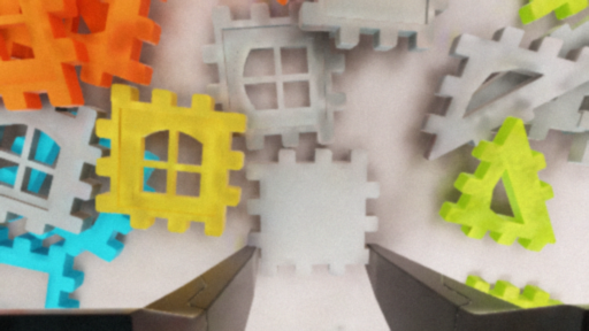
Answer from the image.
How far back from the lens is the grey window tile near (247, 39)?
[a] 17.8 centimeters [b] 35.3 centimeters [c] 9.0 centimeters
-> c
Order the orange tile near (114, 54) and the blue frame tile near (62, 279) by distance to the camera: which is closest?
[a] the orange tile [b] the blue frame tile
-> a
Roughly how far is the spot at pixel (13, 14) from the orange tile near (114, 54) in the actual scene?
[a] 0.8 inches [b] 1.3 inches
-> b
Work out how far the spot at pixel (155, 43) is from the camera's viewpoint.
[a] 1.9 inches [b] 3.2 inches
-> b
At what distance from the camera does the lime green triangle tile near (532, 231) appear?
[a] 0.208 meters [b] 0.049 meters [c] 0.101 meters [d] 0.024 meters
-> c
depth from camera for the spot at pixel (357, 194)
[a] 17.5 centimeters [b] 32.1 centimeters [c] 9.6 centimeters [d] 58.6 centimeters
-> c
